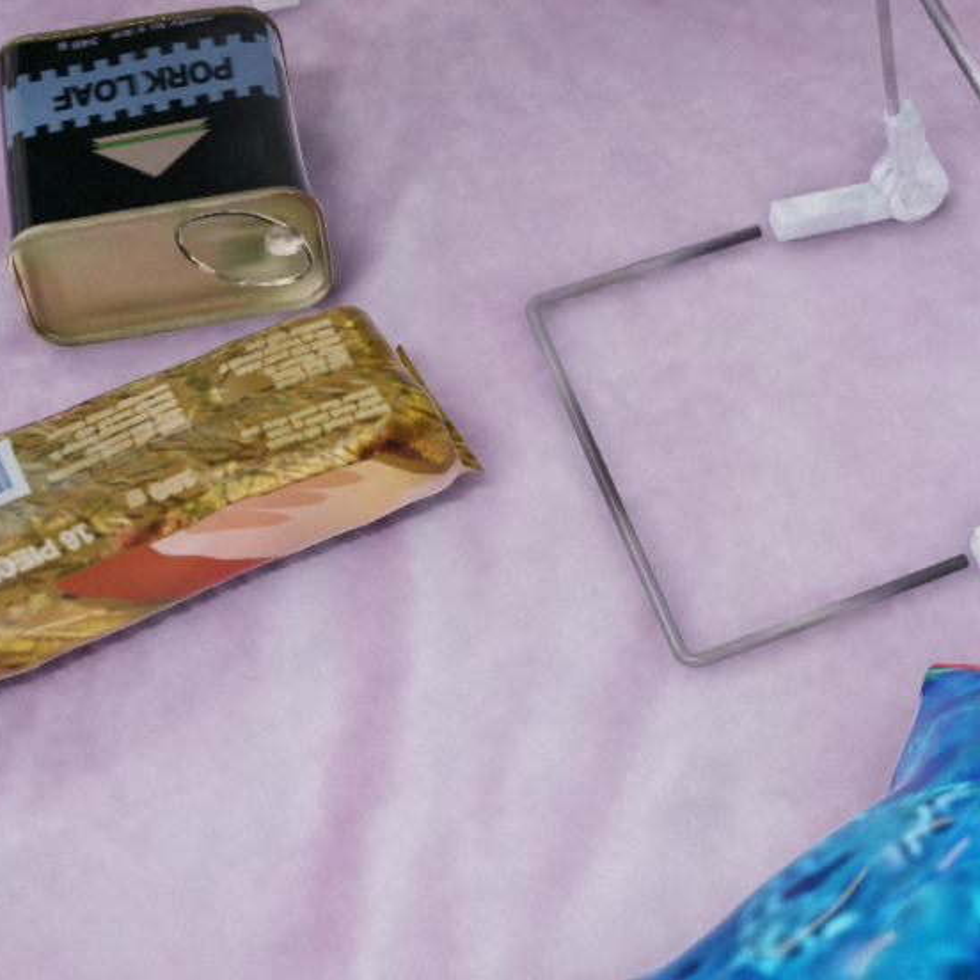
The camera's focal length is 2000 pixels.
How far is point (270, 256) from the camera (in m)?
0.623
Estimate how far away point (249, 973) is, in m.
0.515
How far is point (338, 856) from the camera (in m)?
0.535
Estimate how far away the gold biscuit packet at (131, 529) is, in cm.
55.2
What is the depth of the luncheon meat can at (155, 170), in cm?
65.0
